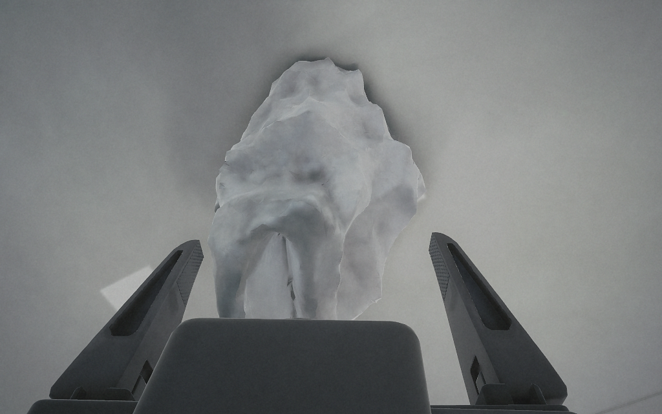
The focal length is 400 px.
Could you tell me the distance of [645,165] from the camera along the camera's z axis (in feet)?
0.662

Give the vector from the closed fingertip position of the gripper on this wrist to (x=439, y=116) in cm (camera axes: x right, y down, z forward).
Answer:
(5.9, -6.2, 3.1)

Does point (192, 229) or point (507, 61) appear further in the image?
point (192, 229)

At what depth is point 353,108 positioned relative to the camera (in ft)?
0.535

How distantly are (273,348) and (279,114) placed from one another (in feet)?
0.415

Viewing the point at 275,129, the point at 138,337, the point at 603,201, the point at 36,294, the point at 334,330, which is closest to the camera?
the point at 334,330

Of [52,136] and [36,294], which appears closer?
[52,136]

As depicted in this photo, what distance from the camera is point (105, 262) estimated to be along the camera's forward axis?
0.225m

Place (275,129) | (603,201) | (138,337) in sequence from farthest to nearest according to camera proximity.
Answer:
(603,201) > (275,129) > (138,337)

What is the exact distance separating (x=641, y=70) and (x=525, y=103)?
0.175ft

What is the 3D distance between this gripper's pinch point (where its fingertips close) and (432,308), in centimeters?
10.6

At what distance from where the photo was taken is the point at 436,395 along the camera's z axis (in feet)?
0.851

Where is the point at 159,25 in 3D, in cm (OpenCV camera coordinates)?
(-7.8, -8.2, 18.0)

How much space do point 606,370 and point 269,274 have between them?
24.2 centimetres

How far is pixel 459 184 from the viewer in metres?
0.206

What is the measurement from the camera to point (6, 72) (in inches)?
7.38

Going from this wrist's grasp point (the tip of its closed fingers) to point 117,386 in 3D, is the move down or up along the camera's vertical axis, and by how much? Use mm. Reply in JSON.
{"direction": "down", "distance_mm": 28}

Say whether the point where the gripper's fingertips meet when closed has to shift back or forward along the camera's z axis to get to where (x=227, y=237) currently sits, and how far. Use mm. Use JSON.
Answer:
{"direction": "back", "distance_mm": 48}

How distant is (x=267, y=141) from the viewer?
13.9 centimetres

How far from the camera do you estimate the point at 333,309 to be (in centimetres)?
14.0

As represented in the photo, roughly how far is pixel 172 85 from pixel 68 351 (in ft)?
0.600

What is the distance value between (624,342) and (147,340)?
0.269 meters

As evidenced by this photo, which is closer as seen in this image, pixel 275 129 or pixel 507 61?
pixel 275 129

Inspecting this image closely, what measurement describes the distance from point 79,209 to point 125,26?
0.099 meters

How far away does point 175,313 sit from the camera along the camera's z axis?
0.137 meters

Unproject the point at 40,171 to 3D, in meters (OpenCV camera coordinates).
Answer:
(-0.150, -0.019, 0.205)

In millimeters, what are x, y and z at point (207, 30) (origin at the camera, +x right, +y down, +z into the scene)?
(-56, -80, 180)
